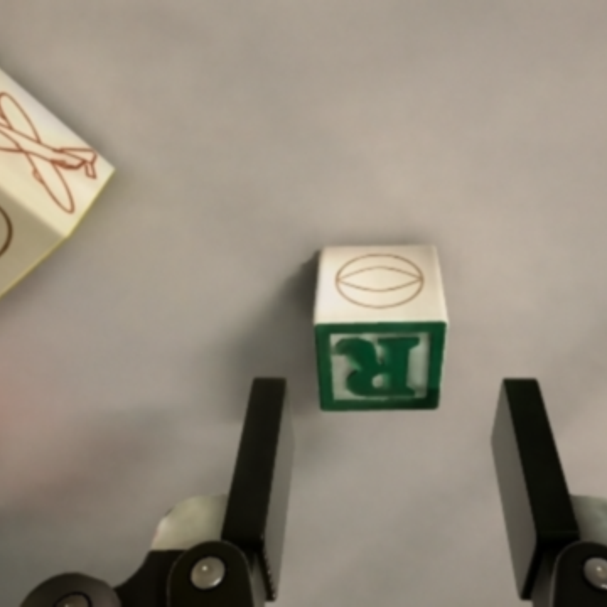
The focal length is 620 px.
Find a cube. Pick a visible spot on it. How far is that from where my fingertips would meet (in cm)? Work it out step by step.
Where the fingertips would meet: pixel (394, 400), depth ≈ 13.7 cm
Cube: pixel (380, 314), depth ≈ 13.8 cm
Forward = object depth − fingertip depth = 13.8 − 13.7 = 0.1 cm
Right of the fingertips ≈ -0.3 cm
Down from the fingertips ≈ -1.9 cm
Total distance = √(forward² + right² + down²) = √(0.1² + (-0.3)² + (-1.9)²) = 1.9 cm
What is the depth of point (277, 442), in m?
0.115
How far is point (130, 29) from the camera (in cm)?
12.7
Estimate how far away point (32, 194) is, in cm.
11.9
